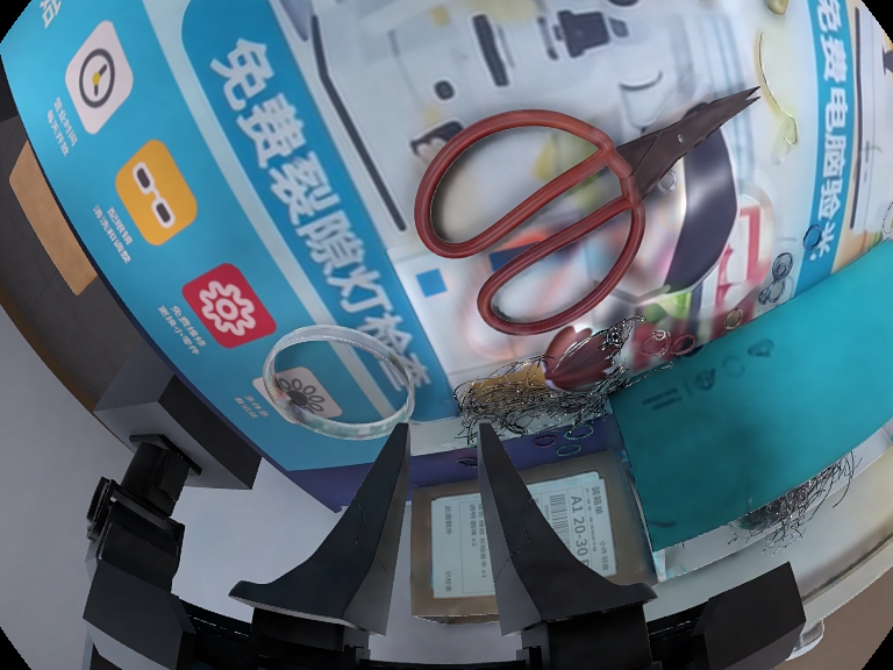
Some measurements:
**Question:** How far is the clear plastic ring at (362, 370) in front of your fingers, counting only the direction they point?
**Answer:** 0.061 metres

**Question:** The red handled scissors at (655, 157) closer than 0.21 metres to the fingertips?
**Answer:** Yes

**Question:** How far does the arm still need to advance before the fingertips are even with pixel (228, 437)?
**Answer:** 0.092 metres

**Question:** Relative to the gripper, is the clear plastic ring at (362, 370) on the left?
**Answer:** Yes

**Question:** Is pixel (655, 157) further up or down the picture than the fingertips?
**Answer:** Up

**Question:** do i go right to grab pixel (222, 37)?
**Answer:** No

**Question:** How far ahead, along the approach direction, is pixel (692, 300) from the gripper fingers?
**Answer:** 0.064 metres

